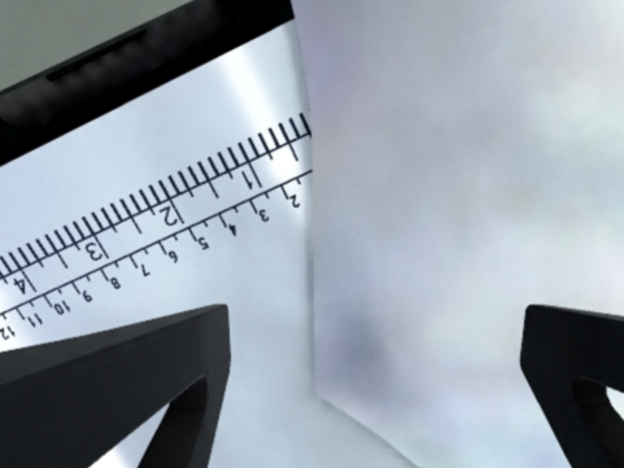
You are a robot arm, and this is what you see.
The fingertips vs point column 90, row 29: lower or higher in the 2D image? lower
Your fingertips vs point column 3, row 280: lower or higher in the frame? lower
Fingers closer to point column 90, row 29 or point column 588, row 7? point column 588, row 7
